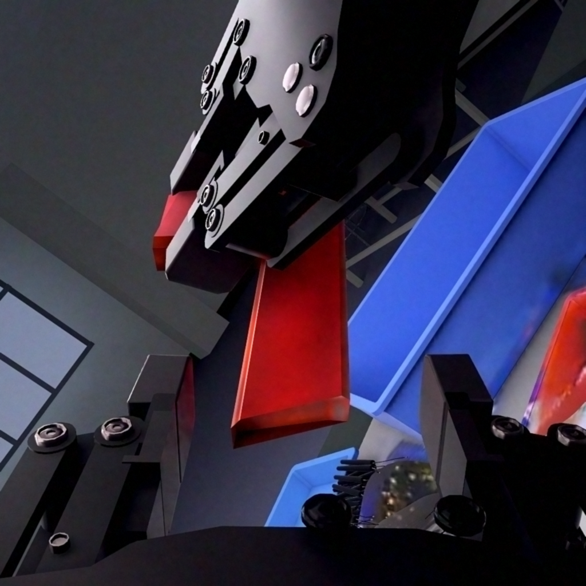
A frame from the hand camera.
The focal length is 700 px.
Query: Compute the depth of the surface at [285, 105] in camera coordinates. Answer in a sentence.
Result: The surface at [285, 105] is at a depth of 123 mm.
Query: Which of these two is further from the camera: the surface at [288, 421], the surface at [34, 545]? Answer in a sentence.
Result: Between the surface at [288, 421] and the surface at [34, 545], the one lying at greater depth is the surface at [288, 421].
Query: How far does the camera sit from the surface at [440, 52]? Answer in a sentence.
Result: In this image, the depth of the surface at [440, 52] is roughly 125 mm.
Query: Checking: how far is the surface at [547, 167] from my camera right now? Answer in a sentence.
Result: In camera coordinates, the surface at [547, 167] has a depth of 998 mm.
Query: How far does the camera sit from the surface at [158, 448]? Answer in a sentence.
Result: From the viewpoint of this photo, the surface at [158, 448] is 106 mm away.
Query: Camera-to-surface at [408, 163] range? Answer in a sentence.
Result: From the viewpoint of this photo, the surface at [408, 163] is 125 mm away.
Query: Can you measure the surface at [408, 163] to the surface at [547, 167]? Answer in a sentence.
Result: The surface at [547, 167] lies at a distance from the surface at [408, 163] of about 950 mm.
